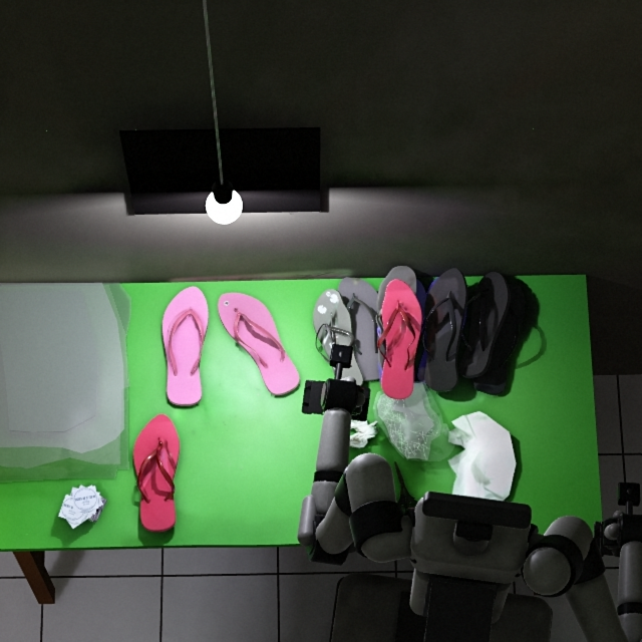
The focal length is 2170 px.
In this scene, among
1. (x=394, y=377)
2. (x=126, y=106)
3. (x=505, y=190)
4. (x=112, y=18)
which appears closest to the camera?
(x=112, y=18)

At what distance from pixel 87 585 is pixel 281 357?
0.857 metres

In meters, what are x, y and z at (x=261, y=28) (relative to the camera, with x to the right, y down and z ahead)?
(-0.097, -0.478, 3.537)

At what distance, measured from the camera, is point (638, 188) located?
4.155 meters

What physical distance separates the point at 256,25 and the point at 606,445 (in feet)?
6.282

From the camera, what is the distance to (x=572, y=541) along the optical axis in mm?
3707

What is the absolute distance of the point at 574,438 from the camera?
4429 mm

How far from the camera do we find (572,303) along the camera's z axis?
4.535m

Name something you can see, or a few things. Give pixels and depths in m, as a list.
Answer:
- black flip flop [490, 314]: 4.485 m
- pink flip flop [395, 323]: 4.429 m

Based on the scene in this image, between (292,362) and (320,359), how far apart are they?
2.35 inches

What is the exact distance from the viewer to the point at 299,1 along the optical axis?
3457 millimetres

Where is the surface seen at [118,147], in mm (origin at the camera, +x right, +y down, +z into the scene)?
(-368, -315, 3946)

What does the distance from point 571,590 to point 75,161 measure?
119.2 cm

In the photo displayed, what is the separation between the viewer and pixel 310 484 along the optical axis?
439.3cm

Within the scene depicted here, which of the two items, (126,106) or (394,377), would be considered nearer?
(126,106)

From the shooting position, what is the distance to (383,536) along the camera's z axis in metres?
3.693

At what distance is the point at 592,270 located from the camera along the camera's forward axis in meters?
4.541

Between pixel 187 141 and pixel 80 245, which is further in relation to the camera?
pixel 80 245
